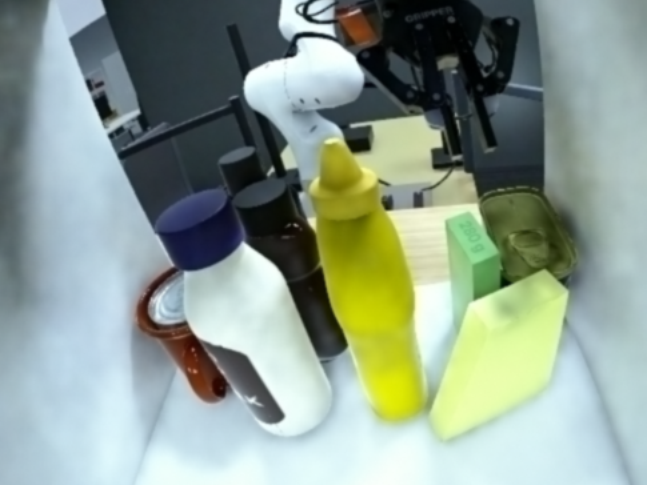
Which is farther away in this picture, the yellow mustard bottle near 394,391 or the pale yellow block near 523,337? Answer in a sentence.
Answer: As for the yellow mustard bottle near 394,391 and the pale yellow block near 523,337, the farther away is the yellow mustard bottle.
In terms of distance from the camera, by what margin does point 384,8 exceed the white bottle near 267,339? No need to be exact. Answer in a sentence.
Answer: The difference in camera distance, point 384,8 minus the white bottle near 267,339, is 0.07m.
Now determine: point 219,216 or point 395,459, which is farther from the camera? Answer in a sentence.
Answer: Comparing point 219,216 with point 395,459, the object at greater depth is point 395,459.
